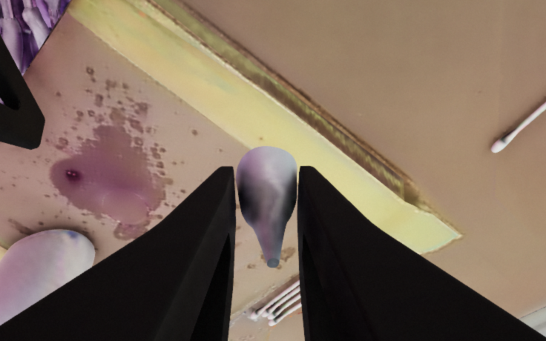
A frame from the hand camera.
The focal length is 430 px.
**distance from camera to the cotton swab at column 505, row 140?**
roughly 0.188 meters

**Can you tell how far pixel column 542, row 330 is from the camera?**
roughly 0.283 meters

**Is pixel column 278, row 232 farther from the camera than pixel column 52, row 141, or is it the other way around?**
pixel column 52, row 141

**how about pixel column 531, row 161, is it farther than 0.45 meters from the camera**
nope

